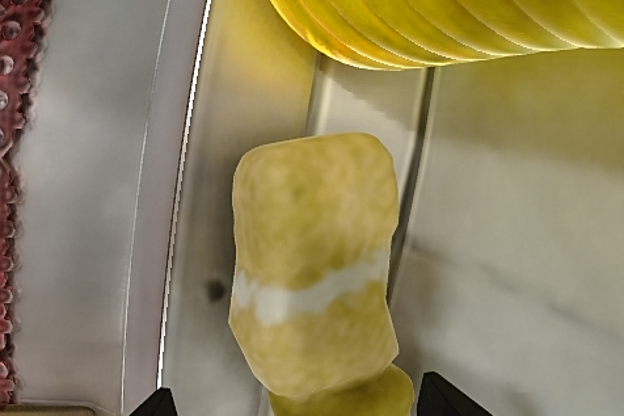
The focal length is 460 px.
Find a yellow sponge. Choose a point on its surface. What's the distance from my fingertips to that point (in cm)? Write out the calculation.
Where the fingertips would meet: at (296, 401), depth ~ 11.2 cm
Yellow sponge: at (296, 264), depth ~ 12.2 cm
Forward = object depth - fingertip depth = 12.2 - 11.2 = 1.0 cm
Right of the fingertips ~ 0.1 cm
Down from the fingertips ~ -3.4 cm
Total distance = sqrt(forward**2 + right**2 + down**2) = sqrt(1.0**2 + 0.1**2 + (-3.4)**2) = 3.5 cm
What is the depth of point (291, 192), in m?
0.118
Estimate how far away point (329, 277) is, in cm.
12.8
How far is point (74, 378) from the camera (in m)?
0.323
